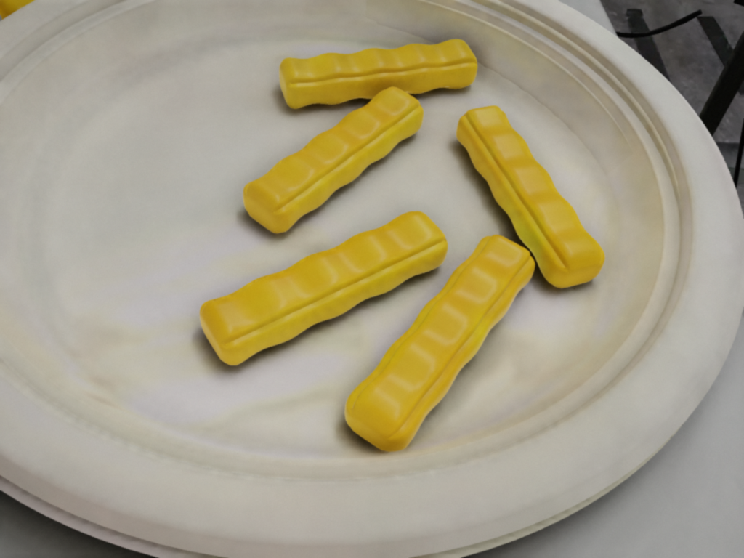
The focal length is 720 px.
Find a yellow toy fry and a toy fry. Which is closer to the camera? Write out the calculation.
Yellow toy fry: at (455, 54), depth ≈ 19.0 cm
Toy fry: at (267, 316), depth ≈ 13.4 cm
Depths: 13.4 < 19.0
Closer: toy fry
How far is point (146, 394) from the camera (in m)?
0.132
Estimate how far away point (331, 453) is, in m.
0.126
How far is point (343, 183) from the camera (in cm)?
16.6
